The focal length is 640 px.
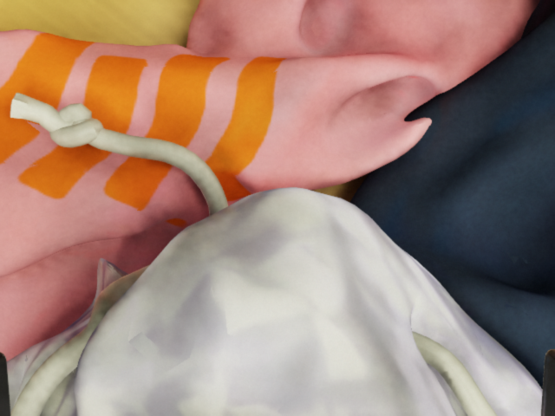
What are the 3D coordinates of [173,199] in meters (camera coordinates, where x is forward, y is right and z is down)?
(0.181, -0.029, -0.002)

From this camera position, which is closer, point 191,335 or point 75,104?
point 191,335

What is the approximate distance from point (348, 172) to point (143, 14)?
0.10 meters

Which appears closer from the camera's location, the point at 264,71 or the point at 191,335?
the point at 191,335

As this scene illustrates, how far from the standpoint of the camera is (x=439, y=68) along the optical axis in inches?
8.07

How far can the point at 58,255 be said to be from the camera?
197 mm

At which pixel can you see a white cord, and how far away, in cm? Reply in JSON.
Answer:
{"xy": [86, 129], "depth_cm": 17.0}

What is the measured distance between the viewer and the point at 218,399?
11.6cm

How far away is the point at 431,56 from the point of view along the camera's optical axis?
0.21 metres

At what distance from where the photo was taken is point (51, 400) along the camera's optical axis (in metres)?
0.14

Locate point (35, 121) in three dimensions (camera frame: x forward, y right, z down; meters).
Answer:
(0.173, -0.065, -0.023)

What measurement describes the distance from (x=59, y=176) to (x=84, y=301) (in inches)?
2.04

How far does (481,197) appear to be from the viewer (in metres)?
0.20

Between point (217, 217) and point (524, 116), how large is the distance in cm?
11.2

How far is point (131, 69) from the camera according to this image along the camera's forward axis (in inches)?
7.18

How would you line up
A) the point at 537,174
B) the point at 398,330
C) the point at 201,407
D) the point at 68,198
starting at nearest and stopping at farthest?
the point at 201,407 → the point at 398,330 → the point at 68,198 → the point at 537,174

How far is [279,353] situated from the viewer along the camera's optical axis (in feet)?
0.39

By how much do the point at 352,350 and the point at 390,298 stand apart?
2.3cm
